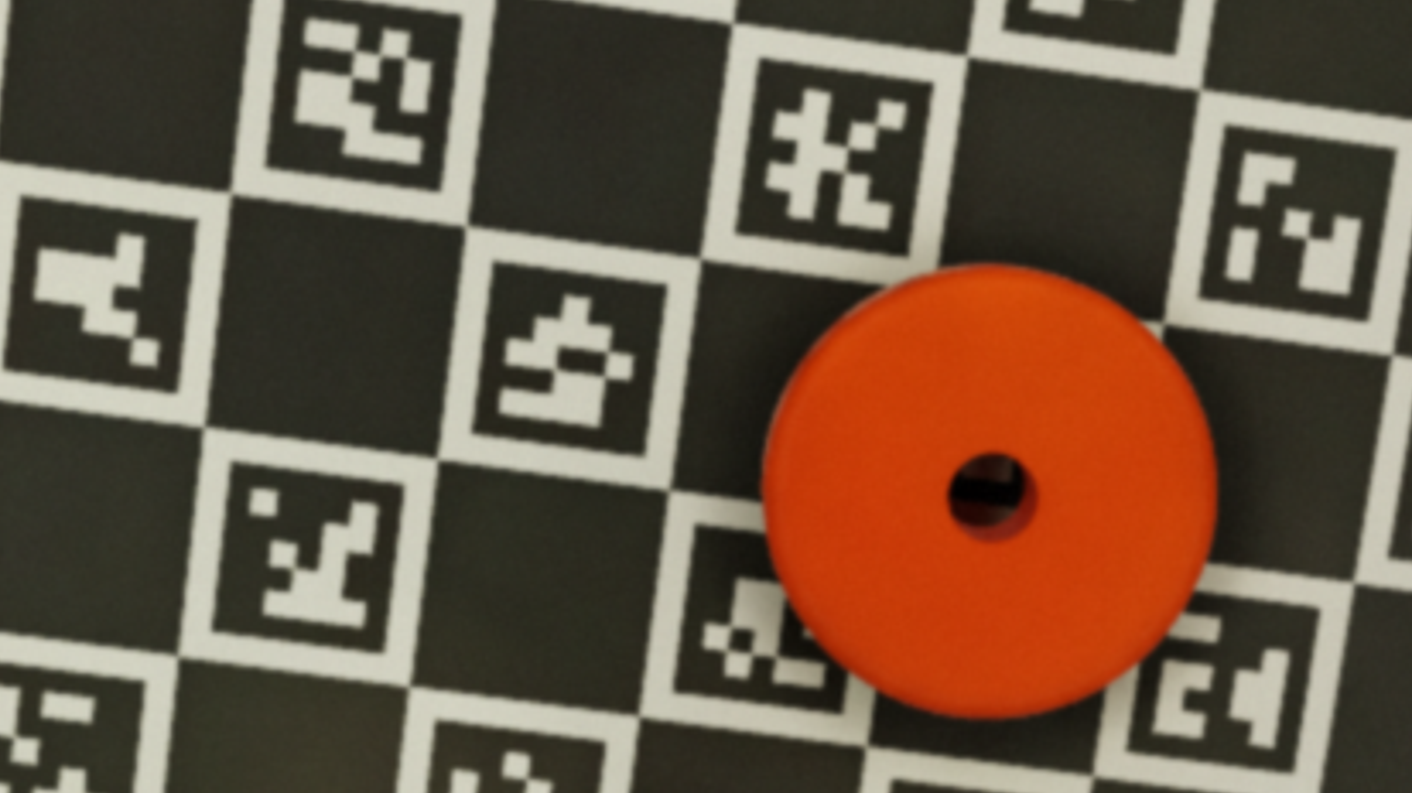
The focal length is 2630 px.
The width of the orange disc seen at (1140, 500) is 3.8 centimetres.
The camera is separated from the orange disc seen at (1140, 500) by 21.8 centimetres.
